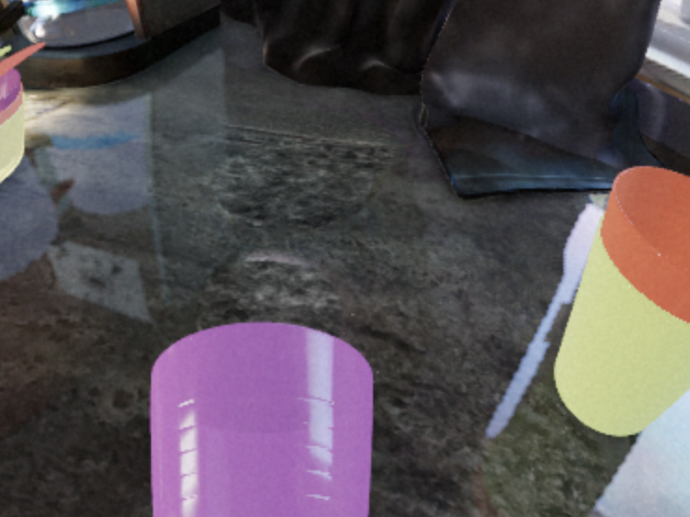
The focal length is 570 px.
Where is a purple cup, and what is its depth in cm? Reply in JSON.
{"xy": [286, 491], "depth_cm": 14.2}
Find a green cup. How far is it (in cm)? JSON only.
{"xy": [612, 346], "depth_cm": 19.2}
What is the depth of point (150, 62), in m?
0.51
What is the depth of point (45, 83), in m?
0.48
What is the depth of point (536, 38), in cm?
33.6
